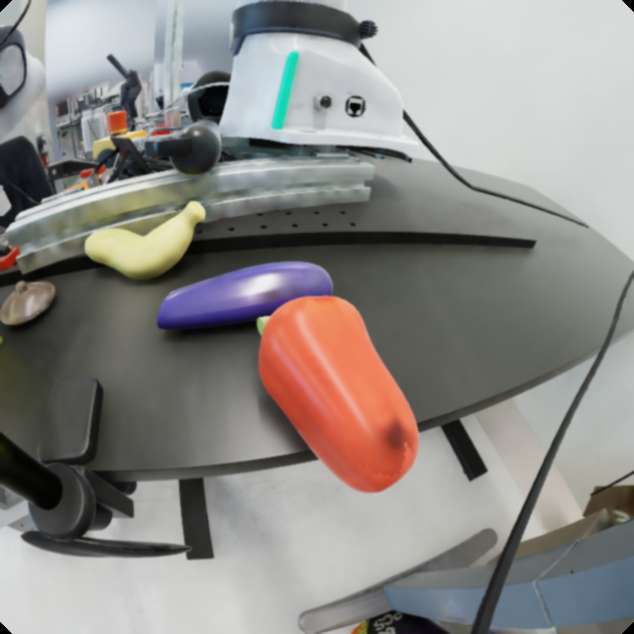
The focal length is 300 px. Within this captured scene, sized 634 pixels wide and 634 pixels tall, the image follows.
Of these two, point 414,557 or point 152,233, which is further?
point 414,557

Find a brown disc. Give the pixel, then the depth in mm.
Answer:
[35, 301], 142 mm

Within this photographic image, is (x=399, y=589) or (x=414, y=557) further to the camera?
(x=414, y=557)

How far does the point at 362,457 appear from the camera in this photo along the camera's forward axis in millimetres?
80

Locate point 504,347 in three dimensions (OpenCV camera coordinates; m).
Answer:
(0.125, 0.020, 0.174)

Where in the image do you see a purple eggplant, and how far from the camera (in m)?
(228,308), 0.148 m

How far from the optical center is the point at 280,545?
1.979 ft

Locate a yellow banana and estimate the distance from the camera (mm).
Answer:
(144, 264), 168 mm

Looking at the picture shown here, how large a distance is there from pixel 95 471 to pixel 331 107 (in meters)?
0.313

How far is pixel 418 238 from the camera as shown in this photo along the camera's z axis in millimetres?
262

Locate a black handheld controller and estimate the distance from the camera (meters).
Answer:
[183,155], 0.164 meters

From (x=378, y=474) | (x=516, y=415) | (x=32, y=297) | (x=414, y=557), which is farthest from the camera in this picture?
(x=516, y=415)

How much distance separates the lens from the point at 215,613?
43.9 centimetres

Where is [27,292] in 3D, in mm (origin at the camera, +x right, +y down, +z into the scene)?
(-199, -17, 140)

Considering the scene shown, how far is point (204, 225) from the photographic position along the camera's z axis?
224 millimetres

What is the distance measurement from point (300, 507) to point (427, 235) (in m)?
0.729

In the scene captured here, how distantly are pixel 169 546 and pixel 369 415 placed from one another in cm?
9.5

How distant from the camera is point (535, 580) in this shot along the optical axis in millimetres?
158

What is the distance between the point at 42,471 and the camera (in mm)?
63

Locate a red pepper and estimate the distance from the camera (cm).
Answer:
(356, 410), 8.3 cm

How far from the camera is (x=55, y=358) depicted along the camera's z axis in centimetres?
12.6

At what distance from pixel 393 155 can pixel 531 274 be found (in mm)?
459
